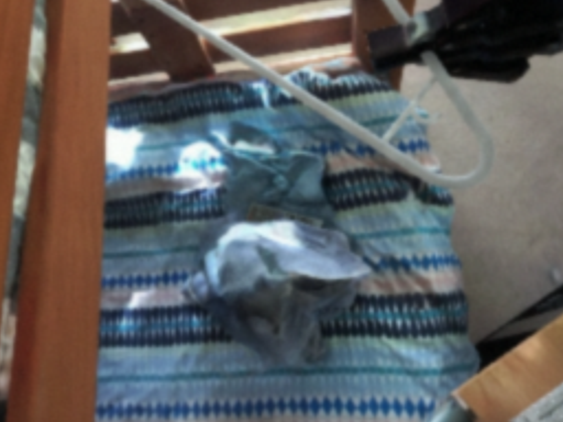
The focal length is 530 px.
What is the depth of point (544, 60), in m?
1.947
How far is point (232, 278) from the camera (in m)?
1.190
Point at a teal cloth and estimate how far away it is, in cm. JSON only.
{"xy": [280, 174], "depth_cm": 134.9}
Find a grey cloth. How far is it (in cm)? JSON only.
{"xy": [273, 284], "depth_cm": 110.5}
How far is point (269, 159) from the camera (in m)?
1.383
